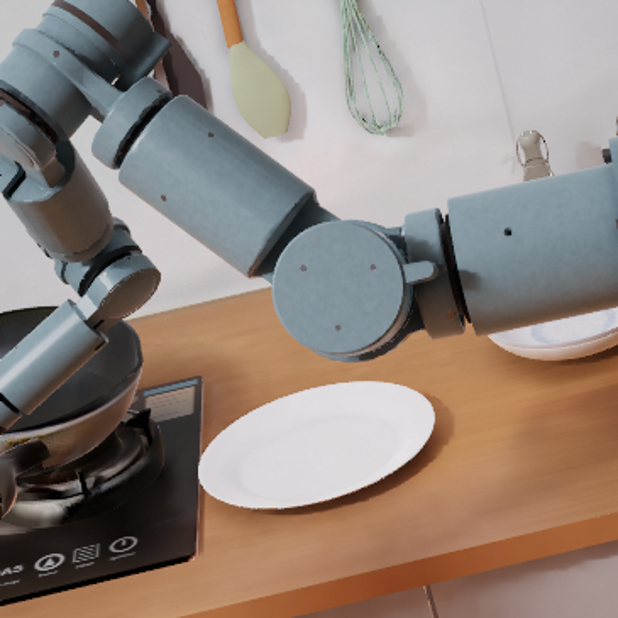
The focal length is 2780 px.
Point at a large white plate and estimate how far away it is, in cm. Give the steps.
Pixel: (319, 427)
Edge pixels: (201, 483), (431, 407)
Apparent span = sqrt((431 - 201)^2 + (483 - 407)^2) = 242 px
Physical span: about 25.3 cm
Depth = focal length * physical span / apparent span = 2780 * 25.3 / 242 = 290.6 cm
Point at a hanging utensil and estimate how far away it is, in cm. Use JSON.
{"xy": [258, 107], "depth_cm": 323.6}
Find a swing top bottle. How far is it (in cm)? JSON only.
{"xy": [535, 160], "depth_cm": 323.8}
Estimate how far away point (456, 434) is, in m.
2.929
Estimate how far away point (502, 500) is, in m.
2.785
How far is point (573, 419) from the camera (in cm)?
290.9
